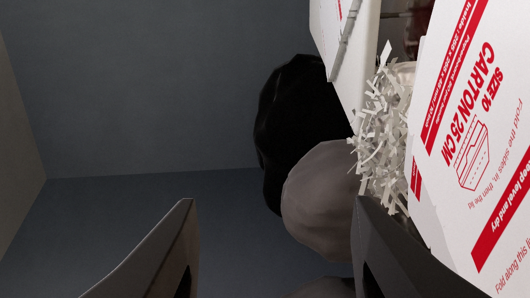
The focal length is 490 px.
> Where does point (x=518, y=139) sit laterally compared with the fingertips?
My estimate is 9.8 inches to the right.
> Where does point (x=516, y=119) sit laterally compared with the fingertips?
My estimate is 9.7 inches to the right.
> Where does point (x=525, y=92) sit laterally compared with the fingertips?
My estimate is 9.7 inches to the right.
> Does the TCP fall short of point (x=518, y=139) after 6 inches along its heading? True or false?
True
